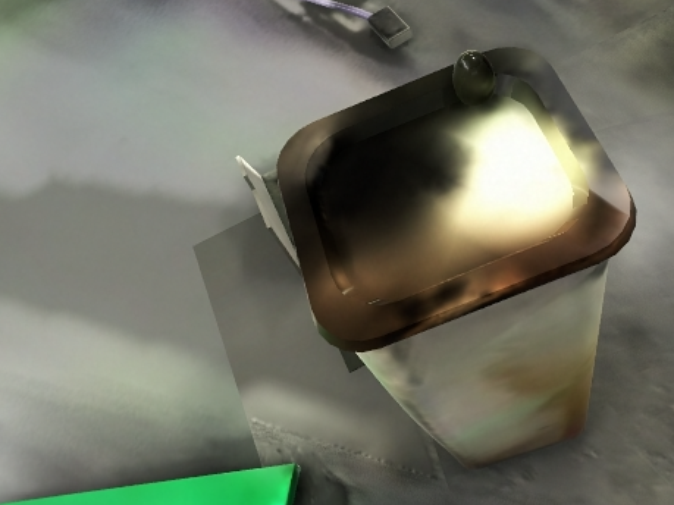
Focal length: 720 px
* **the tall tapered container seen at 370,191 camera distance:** 0.31m
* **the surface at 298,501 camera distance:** 0.54m
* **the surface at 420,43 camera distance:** 0.73m
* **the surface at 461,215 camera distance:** 0.29m
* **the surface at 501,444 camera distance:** 0.46m
